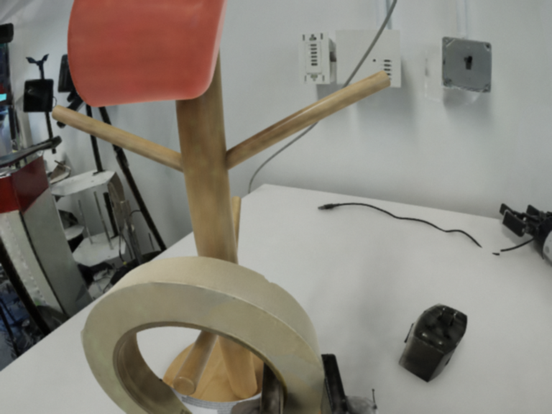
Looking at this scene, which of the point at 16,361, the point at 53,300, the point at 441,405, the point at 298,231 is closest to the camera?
the point at 441,405

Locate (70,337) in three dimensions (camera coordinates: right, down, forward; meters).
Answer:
(-0.262, 0.166, 0.266)

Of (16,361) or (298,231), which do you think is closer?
(16,361)

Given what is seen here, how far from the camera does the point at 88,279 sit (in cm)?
130.3

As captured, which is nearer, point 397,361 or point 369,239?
point 397,361

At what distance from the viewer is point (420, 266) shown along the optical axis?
0.392 metres

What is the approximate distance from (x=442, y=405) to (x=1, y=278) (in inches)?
61.09

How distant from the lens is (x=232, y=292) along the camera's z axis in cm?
9.3

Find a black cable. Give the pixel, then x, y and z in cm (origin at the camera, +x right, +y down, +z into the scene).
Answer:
(320, 208), at (9.3, 0.2, 59.2)

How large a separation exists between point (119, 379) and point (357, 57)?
579 mm

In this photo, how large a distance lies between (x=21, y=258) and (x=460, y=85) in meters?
1.239

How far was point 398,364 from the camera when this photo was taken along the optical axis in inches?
9.49

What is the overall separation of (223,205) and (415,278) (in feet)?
1.116

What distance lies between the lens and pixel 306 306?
33.6 centimetres

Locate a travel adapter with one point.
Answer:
(423,334)

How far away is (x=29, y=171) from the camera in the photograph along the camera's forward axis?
0.657 m

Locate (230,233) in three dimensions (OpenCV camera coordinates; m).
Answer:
(-0.024, 0.014, 0.147)

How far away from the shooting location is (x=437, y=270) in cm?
37.8

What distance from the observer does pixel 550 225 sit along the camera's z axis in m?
0.337
